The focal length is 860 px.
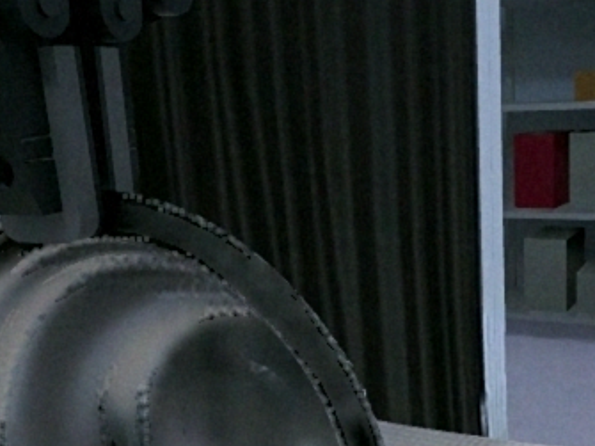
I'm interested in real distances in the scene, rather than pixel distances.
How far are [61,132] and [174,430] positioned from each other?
0.329 feet

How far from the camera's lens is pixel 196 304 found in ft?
0.747

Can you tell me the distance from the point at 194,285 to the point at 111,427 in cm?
5.2

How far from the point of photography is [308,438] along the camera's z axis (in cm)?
21.6

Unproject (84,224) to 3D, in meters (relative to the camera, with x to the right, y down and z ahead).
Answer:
(-0.041, 0.001, 0.175)

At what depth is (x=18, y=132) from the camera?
16.7 centimetres

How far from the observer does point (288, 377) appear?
0.218 metres

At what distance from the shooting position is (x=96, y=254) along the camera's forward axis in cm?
19.5

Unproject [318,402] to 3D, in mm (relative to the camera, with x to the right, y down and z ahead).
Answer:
(5, 45, 214)

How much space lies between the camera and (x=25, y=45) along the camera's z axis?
0.168 metres

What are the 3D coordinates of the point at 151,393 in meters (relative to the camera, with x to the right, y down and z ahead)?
(-0.040, 0.047, 0.241)

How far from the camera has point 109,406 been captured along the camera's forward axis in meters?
0.242

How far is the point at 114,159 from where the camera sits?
18.2cm

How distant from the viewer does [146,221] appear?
176 millimetres
